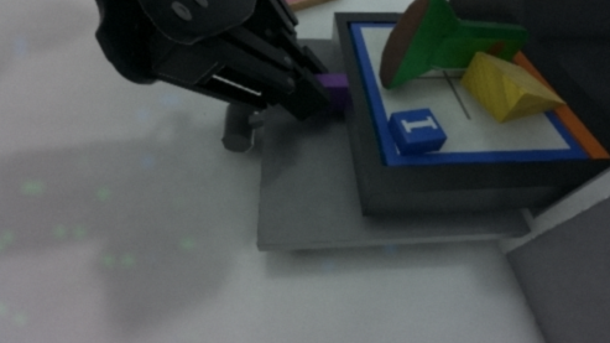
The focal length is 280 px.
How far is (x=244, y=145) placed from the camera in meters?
0.144

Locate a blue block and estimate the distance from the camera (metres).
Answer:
(415, 141), 0.094 metres

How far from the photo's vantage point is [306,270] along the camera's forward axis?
0.404 ft

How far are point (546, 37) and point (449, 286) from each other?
0.188 m

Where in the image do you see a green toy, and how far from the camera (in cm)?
[428,26], 9.8 cm

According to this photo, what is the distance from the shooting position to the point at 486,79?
110 millimetres

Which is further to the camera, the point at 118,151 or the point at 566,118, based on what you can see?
the point at 118,151

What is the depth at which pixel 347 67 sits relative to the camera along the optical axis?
13.1 cm

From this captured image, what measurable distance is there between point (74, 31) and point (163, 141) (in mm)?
154

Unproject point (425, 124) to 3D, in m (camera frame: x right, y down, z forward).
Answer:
(0.045, -0.017, 0.099)

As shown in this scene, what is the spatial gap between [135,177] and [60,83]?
0.106 metres

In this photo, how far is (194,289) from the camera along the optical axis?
0.120 meters

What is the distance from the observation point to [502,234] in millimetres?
108

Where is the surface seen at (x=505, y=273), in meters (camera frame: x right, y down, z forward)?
(0.092, 0.046, 0.121)

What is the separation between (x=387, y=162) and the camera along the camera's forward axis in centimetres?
9.9

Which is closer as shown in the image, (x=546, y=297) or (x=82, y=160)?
(x=546, y=297)

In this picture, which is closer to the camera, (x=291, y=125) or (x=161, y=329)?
(x=161, y=329)

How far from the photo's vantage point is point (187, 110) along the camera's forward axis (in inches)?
7.08

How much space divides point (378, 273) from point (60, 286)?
0.134 meters

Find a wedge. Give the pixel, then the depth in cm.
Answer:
[521,97], 9.8 cm
